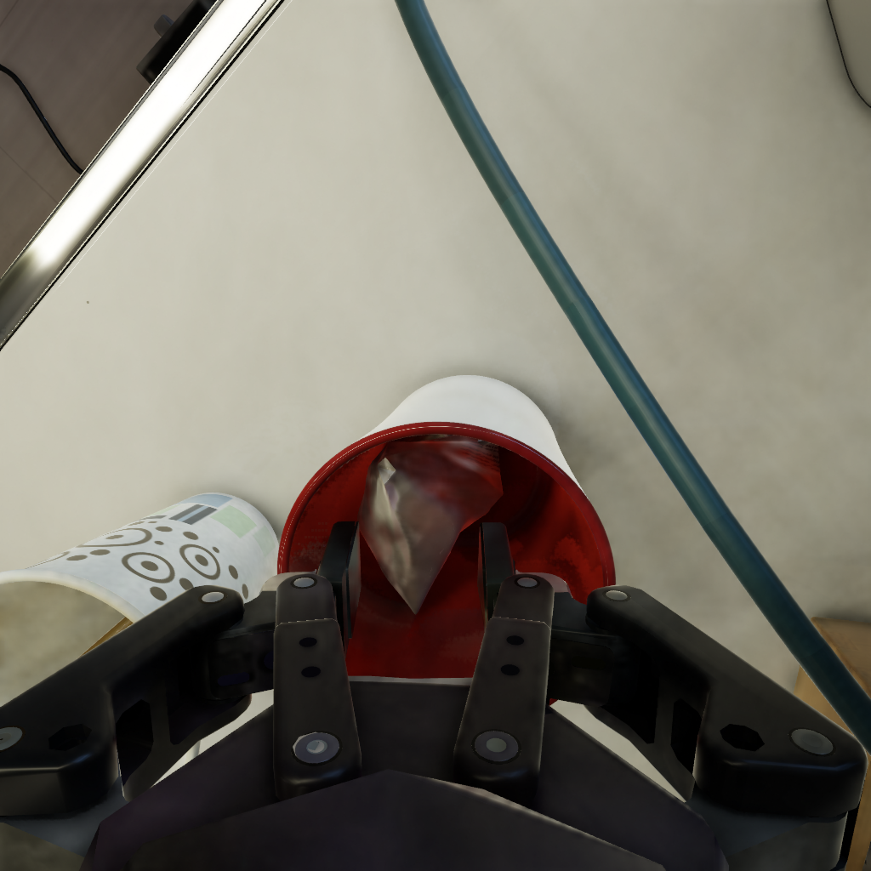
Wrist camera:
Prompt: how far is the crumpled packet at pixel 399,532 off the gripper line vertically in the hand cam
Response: 0.3 centimetres up

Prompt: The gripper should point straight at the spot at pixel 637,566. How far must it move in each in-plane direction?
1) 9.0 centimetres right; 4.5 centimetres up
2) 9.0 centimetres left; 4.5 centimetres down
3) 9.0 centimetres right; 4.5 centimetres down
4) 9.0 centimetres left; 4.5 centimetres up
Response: 3

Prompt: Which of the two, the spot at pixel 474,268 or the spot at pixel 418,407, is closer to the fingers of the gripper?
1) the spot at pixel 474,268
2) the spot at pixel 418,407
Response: 2

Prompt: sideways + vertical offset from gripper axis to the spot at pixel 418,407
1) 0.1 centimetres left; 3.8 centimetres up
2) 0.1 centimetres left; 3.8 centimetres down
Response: 1

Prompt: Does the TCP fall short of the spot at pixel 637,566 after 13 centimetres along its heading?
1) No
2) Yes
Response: 1

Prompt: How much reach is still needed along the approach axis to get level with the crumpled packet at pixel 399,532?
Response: 0.7 centimetres

